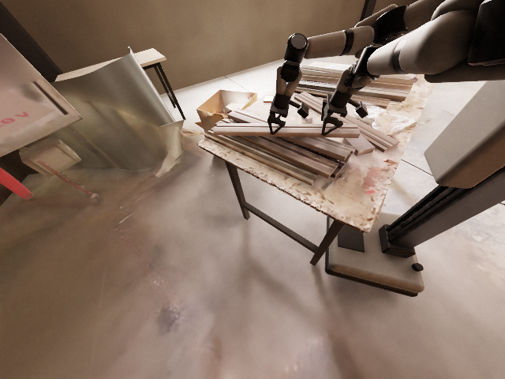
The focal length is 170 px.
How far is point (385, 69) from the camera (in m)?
0.33
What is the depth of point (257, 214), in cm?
118.7
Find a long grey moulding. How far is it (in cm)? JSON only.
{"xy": [390, 96], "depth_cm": 82.3}
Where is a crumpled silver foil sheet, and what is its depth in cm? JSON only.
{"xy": [383, 118], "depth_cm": 75.5}
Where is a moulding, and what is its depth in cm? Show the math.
Pixel: (348, 132)
Endpoints: (213, 129), (359, 131)
Span in pixels = √((359 - 213)² + (131 - 129)²) = 146 px
Physical span ≈ 58.8 cm
Distance = focal length × physical span / span in pixels = 170 × 58.8 / 146 = 68.5 cm
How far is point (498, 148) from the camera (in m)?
0.40
